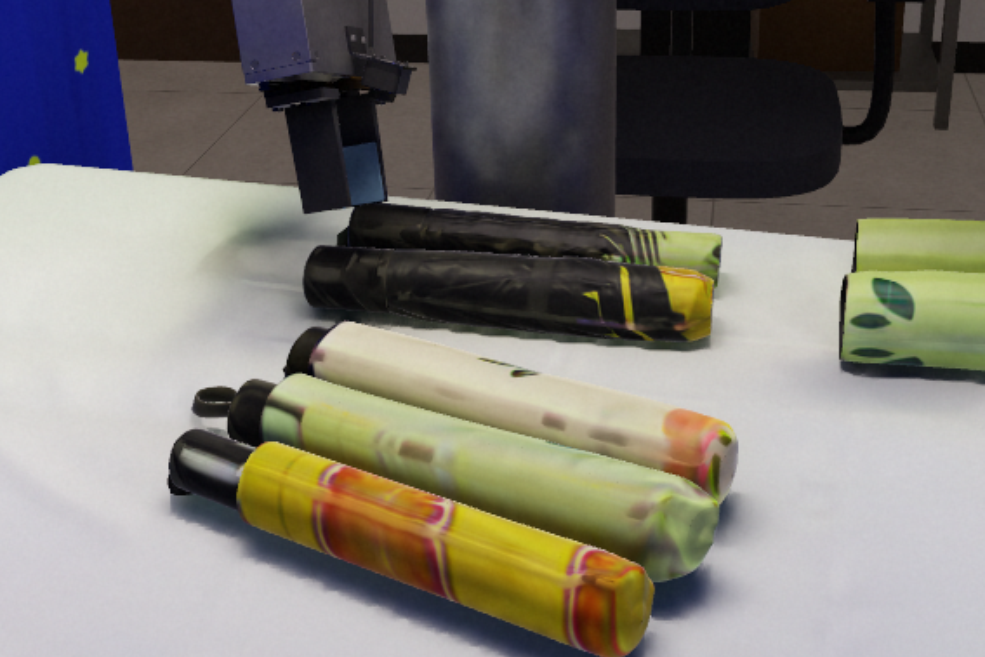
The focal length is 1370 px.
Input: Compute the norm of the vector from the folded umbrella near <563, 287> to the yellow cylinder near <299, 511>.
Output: roughly 0.264 m
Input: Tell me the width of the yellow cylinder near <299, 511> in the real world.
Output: I'd estimate 0.043 m.
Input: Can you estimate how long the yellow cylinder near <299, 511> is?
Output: Best guess, 0.211 m.
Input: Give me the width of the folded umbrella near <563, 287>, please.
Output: About 0.048 m across.
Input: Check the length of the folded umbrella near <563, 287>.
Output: I'd say 0.262 m.
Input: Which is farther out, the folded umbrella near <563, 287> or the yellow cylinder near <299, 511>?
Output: That's the folded umbrella.
